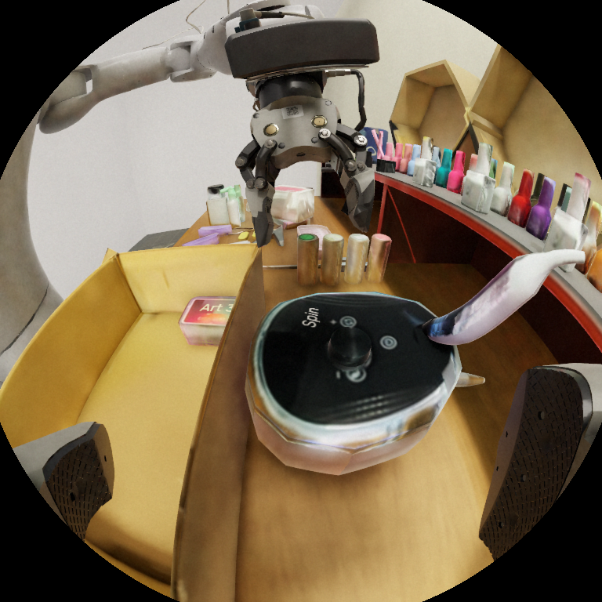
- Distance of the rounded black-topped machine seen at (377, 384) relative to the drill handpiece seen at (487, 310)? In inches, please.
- My estimate is 3.0 inches.
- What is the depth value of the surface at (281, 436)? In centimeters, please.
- It's roughly 10.4 centimeters from the lens.
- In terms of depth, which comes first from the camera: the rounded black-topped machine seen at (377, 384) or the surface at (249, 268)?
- Should be the rounded black-topped machine seen at (377, 384).
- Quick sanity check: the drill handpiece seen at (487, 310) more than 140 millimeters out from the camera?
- No.
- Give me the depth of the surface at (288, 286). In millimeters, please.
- Its depth is about 356 millimeters.
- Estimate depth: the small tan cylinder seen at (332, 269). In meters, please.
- The depth is 0.339 meters.
